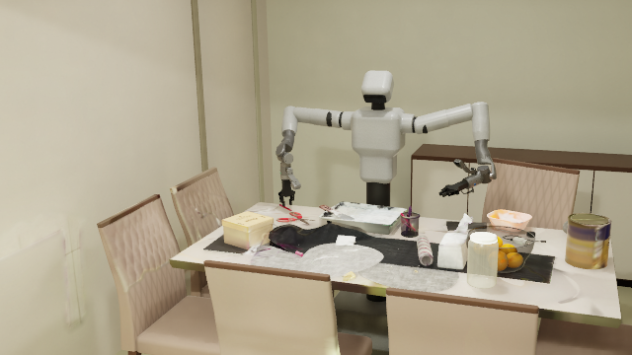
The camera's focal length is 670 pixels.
Judge whether the spot at (368, 113) lies more than 4.5 m away from the camera. Answer yes or no.
no

Judge whether the spot at (375, 277) lies more than 4 m away from the camera. Answer yes or no.
no

Judge whether the spot at (571, 208) lies more than 5 m away from the camera. Answer yes or no.
no

Judge whether the spot at (390, 244) lies more than 1.3 m away from the camera. Answer yes or no.
yes

Judge whether the spot at (608, 236) lies more than 1.5 m away from the camera. Answer yes or no.
yes

